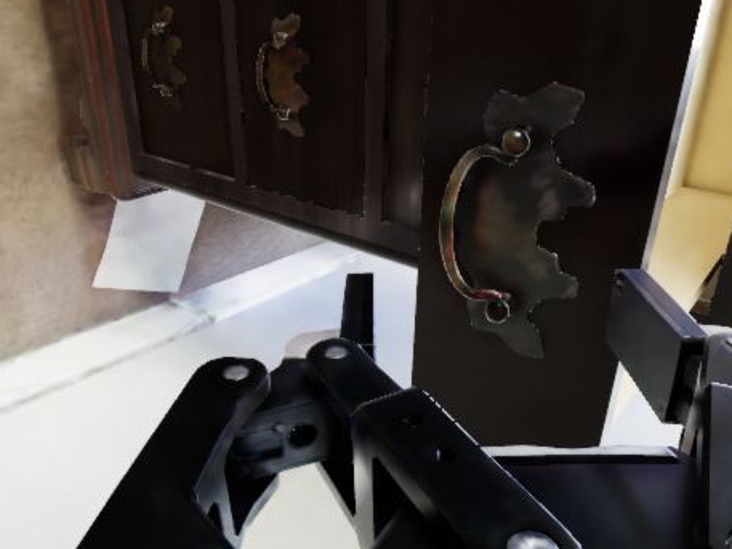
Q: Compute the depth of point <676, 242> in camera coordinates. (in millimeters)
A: Point <676, 242> sits about 448 mm away.
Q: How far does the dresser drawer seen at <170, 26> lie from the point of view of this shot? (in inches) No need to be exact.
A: 24 in from the camera.
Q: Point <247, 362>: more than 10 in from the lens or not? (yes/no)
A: no
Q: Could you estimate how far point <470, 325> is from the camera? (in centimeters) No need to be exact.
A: I'd estimate 25 cm.
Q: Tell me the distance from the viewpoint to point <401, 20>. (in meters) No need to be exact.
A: I'd say 0.46 m.
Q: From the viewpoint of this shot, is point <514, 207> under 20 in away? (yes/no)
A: yes
